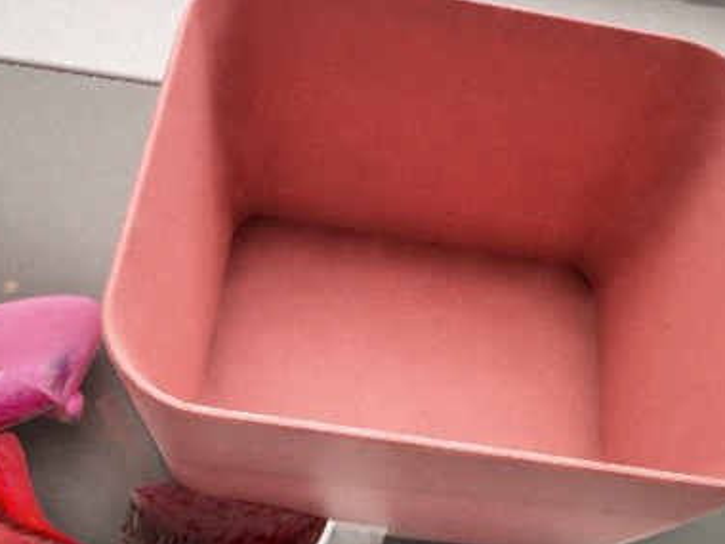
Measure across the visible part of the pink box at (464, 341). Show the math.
Physical span ≈ 16.0 cm
Edges: (428, 539), (525, 9)
Span in pixels = √((525 - 428)² + (539 - 9)²) = 539 px
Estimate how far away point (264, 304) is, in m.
0.32
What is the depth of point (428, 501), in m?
0.23
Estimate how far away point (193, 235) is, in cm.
26.3
